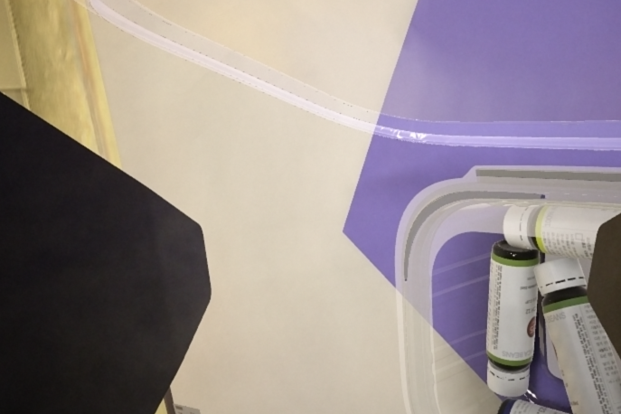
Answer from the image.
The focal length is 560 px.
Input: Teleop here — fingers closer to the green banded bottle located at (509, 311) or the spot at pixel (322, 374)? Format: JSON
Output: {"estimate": "green banded bottle located at (509, 311)"}
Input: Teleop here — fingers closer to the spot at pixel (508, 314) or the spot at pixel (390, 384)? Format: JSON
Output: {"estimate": "spot at pixel (508, 314)"}
